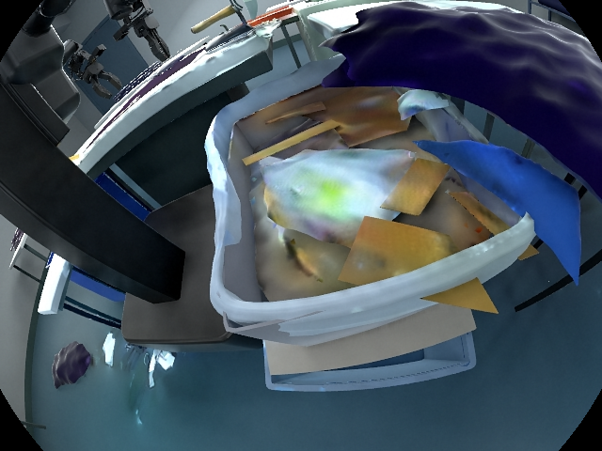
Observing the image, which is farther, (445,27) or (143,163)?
(143,163)

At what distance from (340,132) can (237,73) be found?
15.49 inches

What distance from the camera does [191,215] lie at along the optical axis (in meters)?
0.832

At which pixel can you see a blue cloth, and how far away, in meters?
[475, 161], 0.227 meters

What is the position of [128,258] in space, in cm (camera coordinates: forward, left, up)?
(49.6, 44.9, -8.7)

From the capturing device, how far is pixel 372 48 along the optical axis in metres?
0.244

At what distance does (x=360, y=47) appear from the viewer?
25.5cm

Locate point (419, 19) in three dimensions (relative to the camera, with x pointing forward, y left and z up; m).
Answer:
(0.212, -0.168, 0.291)

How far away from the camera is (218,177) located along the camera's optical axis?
1.098 ft

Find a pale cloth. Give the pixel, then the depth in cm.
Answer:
[327,189], 33.3 cm

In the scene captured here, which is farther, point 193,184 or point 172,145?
point 193,184

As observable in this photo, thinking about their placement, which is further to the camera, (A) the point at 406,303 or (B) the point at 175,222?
(B) the point at 175,222

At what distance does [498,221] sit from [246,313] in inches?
12.52

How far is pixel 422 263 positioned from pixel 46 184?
0.684 metres

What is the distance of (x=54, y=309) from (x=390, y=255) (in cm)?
100.5

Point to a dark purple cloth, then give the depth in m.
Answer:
(418,51), 0.216 m

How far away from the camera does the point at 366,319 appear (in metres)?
0.232

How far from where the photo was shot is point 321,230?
29.9 cm

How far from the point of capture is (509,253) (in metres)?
0.170

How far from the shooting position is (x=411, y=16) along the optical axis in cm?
21.5
